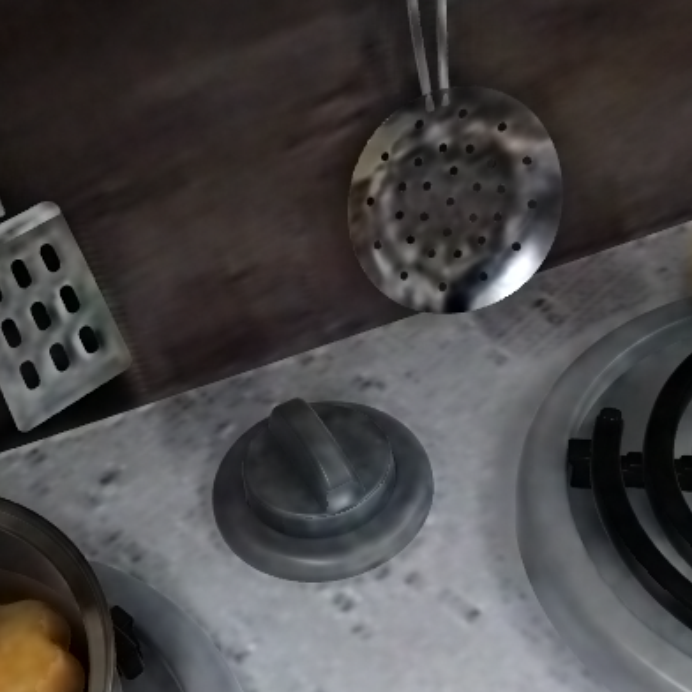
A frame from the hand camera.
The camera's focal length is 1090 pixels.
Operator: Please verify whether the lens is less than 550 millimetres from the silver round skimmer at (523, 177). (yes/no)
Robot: yes
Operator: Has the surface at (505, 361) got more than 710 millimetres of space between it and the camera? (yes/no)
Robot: no
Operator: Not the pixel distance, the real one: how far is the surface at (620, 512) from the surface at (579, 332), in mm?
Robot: 77
